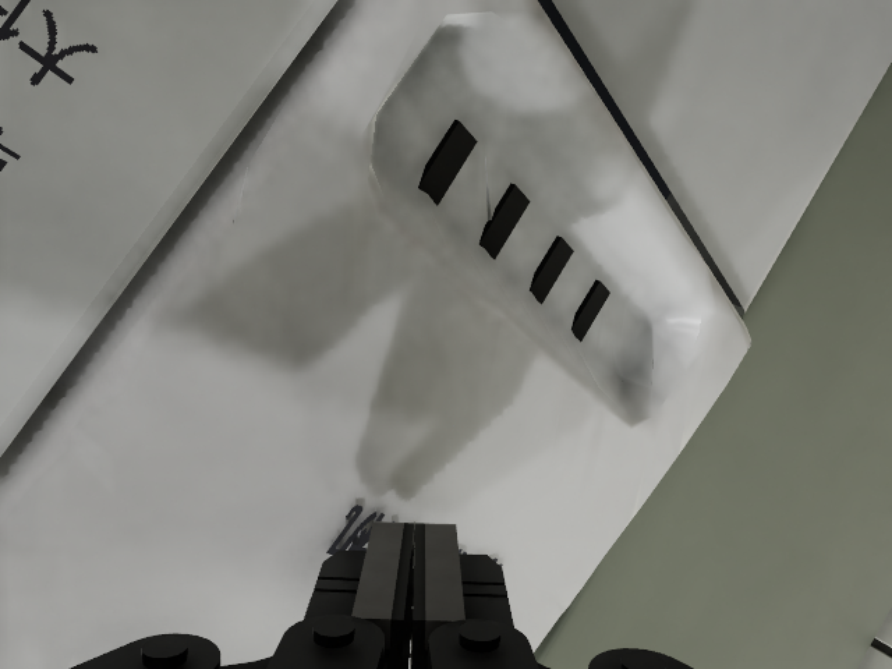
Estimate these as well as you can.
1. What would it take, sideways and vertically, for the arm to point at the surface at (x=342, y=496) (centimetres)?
1.1 cm left / 1.5 cm up
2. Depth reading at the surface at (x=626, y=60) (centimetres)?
roughly 15.7 cm
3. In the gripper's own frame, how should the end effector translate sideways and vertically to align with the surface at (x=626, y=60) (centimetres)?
3.5 cm right / 8.5 cm up
